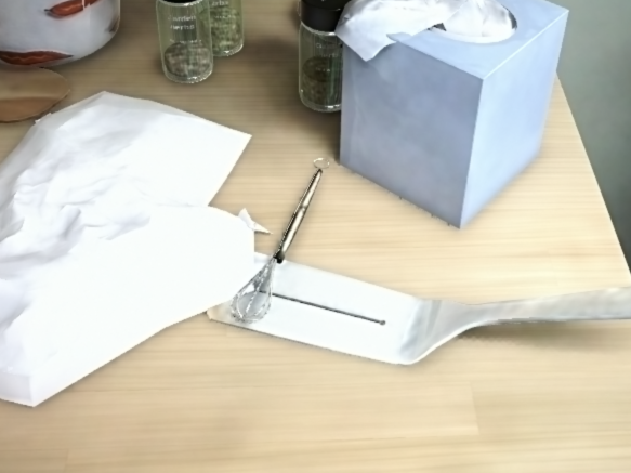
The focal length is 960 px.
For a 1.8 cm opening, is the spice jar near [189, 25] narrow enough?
no
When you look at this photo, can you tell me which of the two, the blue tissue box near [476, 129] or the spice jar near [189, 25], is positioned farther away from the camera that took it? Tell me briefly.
The spice jar.
